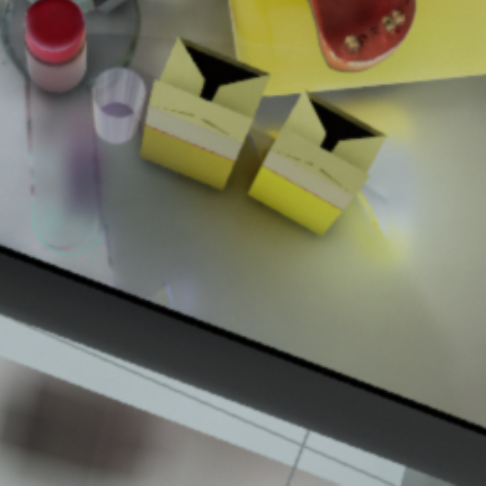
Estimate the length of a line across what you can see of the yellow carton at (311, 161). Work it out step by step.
Physical span ~ 5.2 cm
Opposite edges: (275, 141), (359, 188)
Span in pixels = sqrt((359 - 275)**2 + (188 - 141)**2) = 96 px
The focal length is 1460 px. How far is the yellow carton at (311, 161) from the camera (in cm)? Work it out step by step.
Depth = focal length * physical span / span in pixels = 1460 * 5.2 / 96 = 79.1 cm
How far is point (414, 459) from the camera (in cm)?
118.1
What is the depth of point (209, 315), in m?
0.882
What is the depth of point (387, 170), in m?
0.921
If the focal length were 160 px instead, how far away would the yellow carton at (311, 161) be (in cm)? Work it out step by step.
Depth = focal length * physical span / span in pixels = 160 * 5.2 / 96 = 8.7 cm
